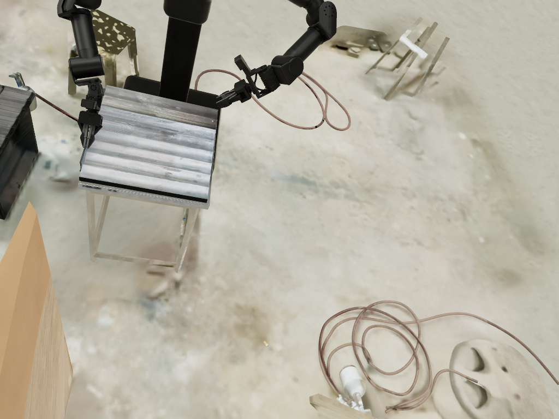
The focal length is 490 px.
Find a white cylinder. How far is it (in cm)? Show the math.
Pixel: (358, 387)
Opposite edges: (338, 395), (366, 389)
Apparent size = sqrt((366 - 338)**2 + (395 - 389)**2) = 29 px
Real size ~ 13.7 cm
Distance from the camera = focal length * real size / apparent size = 490 * 13.7 / 29 = 231.5 cm
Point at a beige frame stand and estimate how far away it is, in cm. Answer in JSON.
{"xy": [90, 196], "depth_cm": 191.4}
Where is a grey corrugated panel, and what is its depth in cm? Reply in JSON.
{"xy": [139, 136], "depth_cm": 199.4}
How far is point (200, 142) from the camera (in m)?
2.071
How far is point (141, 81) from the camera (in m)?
2.815
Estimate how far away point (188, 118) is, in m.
2.121
